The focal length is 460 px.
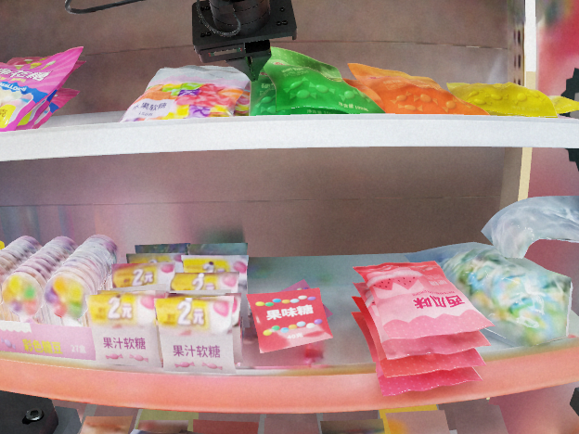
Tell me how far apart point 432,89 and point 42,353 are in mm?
598

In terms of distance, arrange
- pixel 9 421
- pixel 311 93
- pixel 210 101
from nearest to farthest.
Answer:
pixel 9 421 → pixel 311 93 → pixel 210 101

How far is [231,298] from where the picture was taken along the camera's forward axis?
1.650 feet

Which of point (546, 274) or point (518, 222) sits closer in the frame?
point (518, 222)

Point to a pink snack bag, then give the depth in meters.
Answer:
(406, 290), 0.539 meters

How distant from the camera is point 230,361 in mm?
515

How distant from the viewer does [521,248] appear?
53.0 cm

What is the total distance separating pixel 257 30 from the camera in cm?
41.6

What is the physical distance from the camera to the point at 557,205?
22.19 inches

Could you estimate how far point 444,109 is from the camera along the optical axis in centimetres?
48.3

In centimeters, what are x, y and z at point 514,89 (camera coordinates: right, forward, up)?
(27.3, 49.8, 15.1)

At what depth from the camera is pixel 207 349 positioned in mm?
507

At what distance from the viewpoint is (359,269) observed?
0.631 metres

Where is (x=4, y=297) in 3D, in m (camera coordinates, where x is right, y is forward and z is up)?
(-0.371, 0.519, -0.109)

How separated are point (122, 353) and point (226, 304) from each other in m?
0.149

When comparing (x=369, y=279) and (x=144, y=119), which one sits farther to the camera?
(x=369, y=279)

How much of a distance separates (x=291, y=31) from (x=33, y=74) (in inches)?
15.56

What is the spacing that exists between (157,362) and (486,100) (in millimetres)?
504

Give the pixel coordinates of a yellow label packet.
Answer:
(202, 350)
